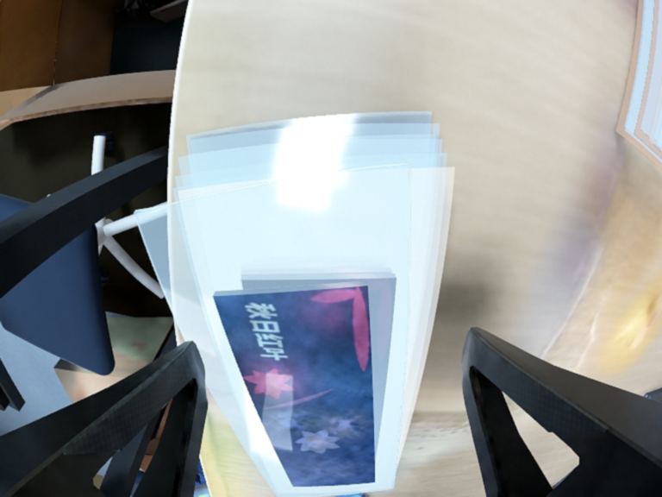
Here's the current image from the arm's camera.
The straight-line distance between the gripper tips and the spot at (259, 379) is 3cm.
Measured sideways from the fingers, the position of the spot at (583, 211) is 11cm to the right.
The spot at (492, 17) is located 13cm from the end effector's fingertips.
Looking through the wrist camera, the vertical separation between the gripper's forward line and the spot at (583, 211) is 4cm up.
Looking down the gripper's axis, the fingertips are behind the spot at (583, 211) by 4cm.
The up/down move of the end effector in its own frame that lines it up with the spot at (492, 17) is 11cm up.
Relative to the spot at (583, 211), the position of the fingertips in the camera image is lower.
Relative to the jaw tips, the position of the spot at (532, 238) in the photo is higher.
